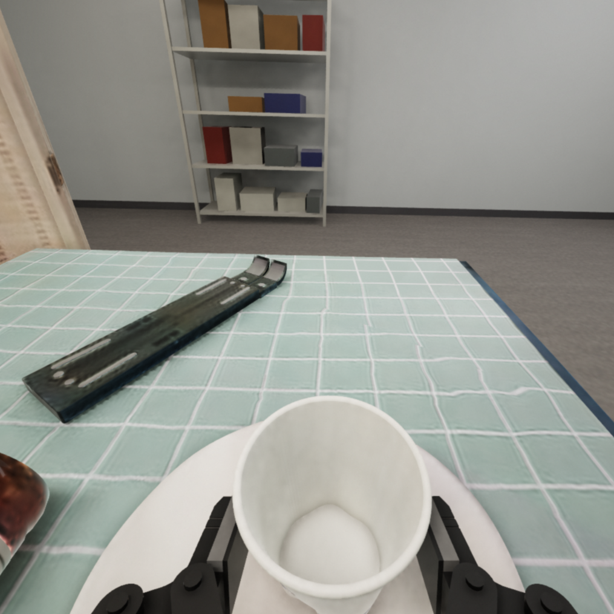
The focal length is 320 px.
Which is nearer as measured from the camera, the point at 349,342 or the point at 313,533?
the point at 313,533

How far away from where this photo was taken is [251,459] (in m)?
0.131

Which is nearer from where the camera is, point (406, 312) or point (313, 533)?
point (313, 533)

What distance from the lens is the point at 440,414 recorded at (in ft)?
0.801

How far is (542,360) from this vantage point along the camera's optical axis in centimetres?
29.1

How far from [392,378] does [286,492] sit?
0.145 metres

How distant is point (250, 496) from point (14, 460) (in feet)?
0.407

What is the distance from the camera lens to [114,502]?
199 millimetres

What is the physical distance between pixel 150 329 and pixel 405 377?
24.5 centimetres

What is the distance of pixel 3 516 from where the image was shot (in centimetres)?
15.5

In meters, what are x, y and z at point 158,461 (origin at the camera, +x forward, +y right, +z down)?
(0.221, -0.096, 0.100)

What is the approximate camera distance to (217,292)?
38.2 cm

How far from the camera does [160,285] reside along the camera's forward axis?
426mm

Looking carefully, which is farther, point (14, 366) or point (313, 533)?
point (14, 366)

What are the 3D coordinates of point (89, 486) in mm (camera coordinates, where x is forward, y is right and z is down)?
(207, -129, 108)

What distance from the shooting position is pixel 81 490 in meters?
0.205

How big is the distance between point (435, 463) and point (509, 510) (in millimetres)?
45
